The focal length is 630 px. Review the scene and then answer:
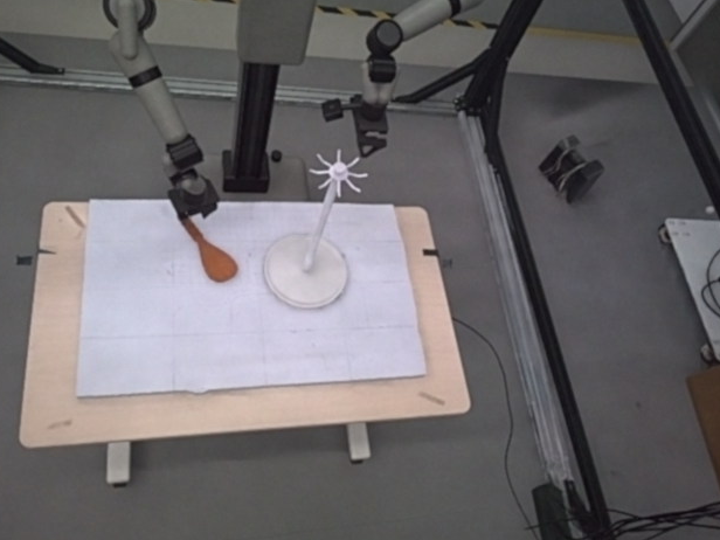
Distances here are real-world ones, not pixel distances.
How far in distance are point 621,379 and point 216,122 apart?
190.1 cm

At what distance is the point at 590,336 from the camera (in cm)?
250.3

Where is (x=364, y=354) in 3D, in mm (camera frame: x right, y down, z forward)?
(10, 203, 1516)

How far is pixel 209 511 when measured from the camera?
186.4 cm

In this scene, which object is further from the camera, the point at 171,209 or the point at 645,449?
the point at 645,449

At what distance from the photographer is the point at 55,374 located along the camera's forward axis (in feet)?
4.422

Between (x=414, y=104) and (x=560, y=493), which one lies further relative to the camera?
(x=414, y=104)

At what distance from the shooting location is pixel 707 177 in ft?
5.265

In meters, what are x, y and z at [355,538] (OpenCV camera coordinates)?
(-0.012, 0.815, 1.923)

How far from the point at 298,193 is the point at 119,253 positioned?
884mm

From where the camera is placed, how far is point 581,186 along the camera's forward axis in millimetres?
2712

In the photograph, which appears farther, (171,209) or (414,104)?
(414,104)

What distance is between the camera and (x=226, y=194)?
7.214 feet

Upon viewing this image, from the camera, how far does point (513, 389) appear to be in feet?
7.555

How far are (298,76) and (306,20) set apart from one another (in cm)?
140.2

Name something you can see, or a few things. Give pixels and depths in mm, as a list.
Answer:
- dark grey blocks (582,173): 2686 mm
- white hook stand (298,268): 1577 mm
- brown wooden rice paddle (216,261): 1538 mm

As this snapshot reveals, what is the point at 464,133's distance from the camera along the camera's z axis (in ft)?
9.368

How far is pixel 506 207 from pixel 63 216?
178.2 centimetres
